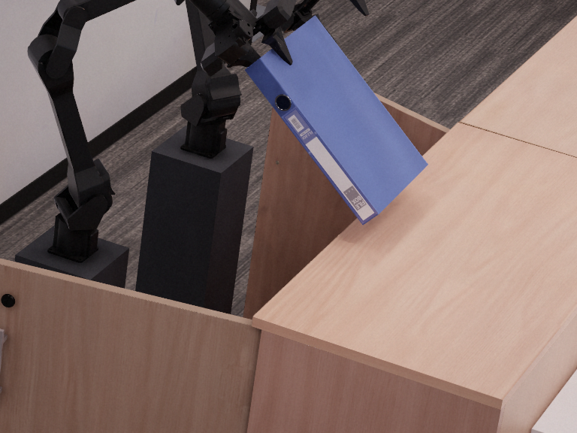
Q: Where along the depth axis is the point at <350, 257>, counting from the camera? No need to be exact. Answer in a sentence.
A: I'd say 4.2 metres.
Q: Who is nearer to the camera, the point at <382, 337> or the point at <492, 112>? Answer in a sentence.
A: I'd say the point at <382, 337>.
Q: Quick check: how far is the point at <109, 313> from the blue folder at pixel <352, 116>? No need to be exact. Tell me briefly.
A: Estimated: 0.6 metres.
